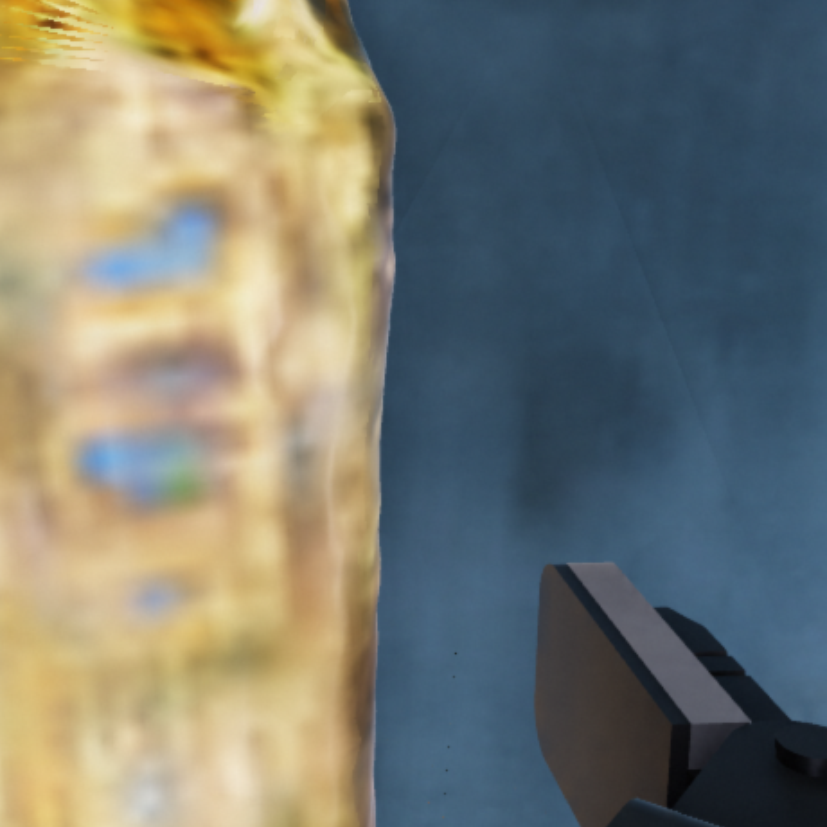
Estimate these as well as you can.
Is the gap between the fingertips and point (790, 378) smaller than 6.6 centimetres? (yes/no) No.
